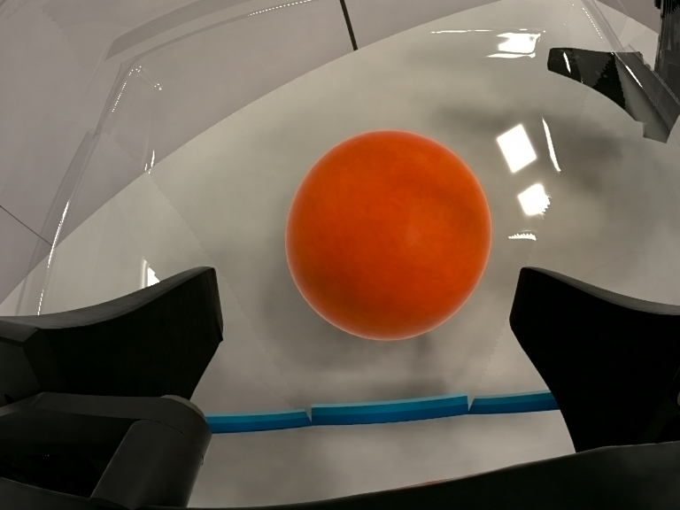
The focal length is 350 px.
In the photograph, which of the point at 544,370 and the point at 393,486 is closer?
the point at 544,370

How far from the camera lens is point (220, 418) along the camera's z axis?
117mm

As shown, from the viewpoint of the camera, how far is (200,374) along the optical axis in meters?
0.088

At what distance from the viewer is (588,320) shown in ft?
0.222

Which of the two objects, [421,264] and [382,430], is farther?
[382,430]

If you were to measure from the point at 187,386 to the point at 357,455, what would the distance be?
0.325 ft

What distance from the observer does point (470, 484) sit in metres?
0.014

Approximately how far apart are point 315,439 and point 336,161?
128 mm

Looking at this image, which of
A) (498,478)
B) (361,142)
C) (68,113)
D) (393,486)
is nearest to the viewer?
(498,478)

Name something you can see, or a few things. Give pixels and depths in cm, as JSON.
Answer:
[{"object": "orange fruit", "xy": [360, 245], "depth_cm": 9.4}]

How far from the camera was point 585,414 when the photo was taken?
0.063 metres

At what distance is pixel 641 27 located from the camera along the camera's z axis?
9.78 inches

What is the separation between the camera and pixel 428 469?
13.2cm

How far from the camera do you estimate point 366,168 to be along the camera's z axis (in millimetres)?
96

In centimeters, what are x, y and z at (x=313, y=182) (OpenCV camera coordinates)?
(-0.8, -2.3, 10.6)

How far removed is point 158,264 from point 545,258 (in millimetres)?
255

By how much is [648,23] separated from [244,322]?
0.743 metres

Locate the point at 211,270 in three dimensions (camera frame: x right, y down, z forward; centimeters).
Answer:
(-3.8, 0.5, 9.8)
